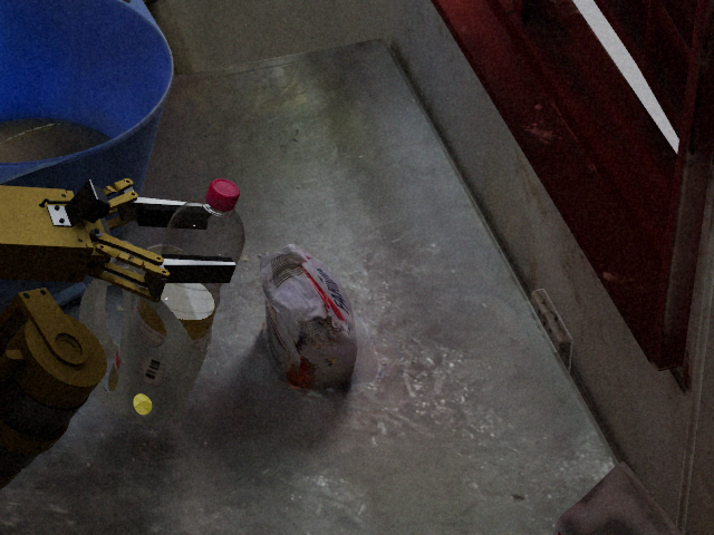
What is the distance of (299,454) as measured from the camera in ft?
7.86

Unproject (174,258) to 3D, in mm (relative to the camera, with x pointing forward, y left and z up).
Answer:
(2233, 162, 8)

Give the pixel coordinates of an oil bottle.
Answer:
[212,216]

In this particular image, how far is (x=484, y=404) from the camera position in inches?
96.40

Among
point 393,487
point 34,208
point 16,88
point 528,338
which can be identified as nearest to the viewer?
point 34,208

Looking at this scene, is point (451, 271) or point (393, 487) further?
point (451, 271)

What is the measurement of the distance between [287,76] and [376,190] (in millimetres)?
219

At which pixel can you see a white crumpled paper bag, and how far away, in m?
[322, 320], 2.391 m

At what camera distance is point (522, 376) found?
2478 millimetres

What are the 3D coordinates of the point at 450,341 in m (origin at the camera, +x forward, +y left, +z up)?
(2.512, -0.093, -0.074)

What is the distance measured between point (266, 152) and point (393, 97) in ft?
0.56

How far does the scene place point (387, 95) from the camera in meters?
2.80

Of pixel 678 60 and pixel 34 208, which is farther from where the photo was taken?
pixel 678 60

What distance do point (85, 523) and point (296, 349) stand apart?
0.27 m

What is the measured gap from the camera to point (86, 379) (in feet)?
6.34

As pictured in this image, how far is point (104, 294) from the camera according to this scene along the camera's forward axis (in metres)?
2.37

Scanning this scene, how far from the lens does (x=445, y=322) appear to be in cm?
253.3

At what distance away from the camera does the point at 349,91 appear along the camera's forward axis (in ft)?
9.21

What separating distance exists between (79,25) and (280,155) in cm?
25.8

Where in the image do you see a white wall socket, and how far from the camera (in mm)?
[546, 310], 2528 mm
